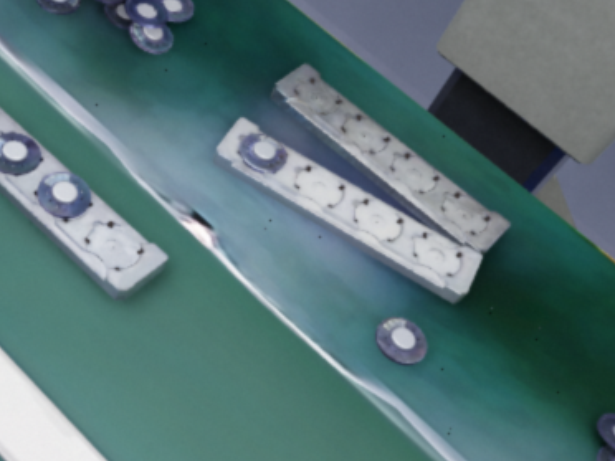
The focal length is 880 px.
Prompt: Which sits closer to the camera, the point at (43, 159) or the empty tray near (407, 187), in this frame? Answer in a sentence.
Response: Depth-wise, of the point at (43, 159) and the empty tray near (407, 187), the nearer is the point at (43, 159).

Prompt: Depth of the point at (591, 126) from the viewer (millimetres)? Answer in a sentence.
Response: The z-distance from the camera to the point at (591, 126) is 768 mm.

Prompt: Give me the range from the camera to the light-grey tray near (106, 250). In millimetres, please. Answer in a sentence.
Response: The distance between the camera and the light-grey tray near (106, 250) comes out to 581 mm.

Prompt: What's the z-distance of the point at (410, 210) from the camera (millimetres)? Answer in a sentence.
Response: The distance from the camera to the point at (410, 210) is 717 mm.

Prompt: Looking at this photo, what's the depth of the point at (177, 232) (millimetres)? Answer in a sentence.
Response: The depth of the point at (177, 232) is 625 mm.

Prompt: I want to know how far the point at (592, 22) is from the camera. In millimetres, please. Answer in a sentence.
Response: In this image, the depth of the point at (592, 22) is roughly 728 mm.

